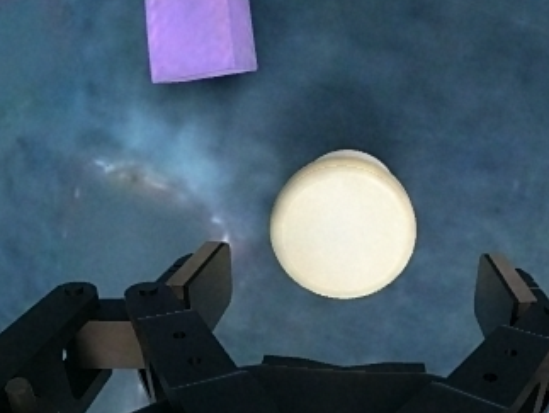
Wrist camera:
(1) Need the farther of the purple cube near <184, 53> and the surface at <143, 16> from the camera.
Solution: the surface at <143, 16>
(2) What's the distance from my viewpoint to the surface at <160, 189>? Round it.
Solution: roughly 23 centimetres
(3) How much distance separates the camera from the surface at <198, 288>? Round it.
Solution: roughly 12 centimetres
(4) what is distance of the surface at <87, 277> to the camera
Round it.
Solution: roughly 26 centimetres
